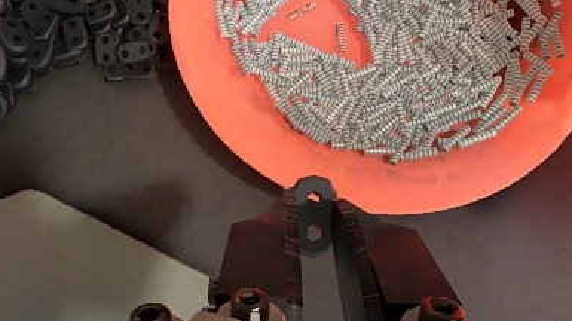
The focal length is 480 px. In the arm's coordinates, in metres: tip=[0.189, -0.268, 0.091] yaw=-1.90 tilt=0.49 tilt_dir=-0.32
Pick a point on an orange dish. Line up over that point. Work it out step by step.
Orange dish: at (204, 48)
Where the gripper would land: (296, 226)
Offset right in the picture: about -0.047 m
Offset up in the picture: about 0.083 m
Picture right, in the arm's axes = (cos(yaw), sin(yaw)) = (cos(-1.90), sin(-1.90)) = (-0.323, -0.946)
Picture up, in the arm's axes = (-sin(yaw), cos(yaw)) = (0.946, -0.323)
Move = offset right * picture right + offset up * picture up = -0.047 * (-0.323, -0.946) + 0.083 * (0.946, -0.323) = (0.094, 0.018) m
Target = tip + move = (0.189, -0.268) + (0.094, 0.018) = (0.283, -0.250) m
Length of the move = sqrt(0.094^2 + 0.018^2) = 0.096 m
Lined up before moving (within 0.02 m)? 0.096 >= 0.02, so no
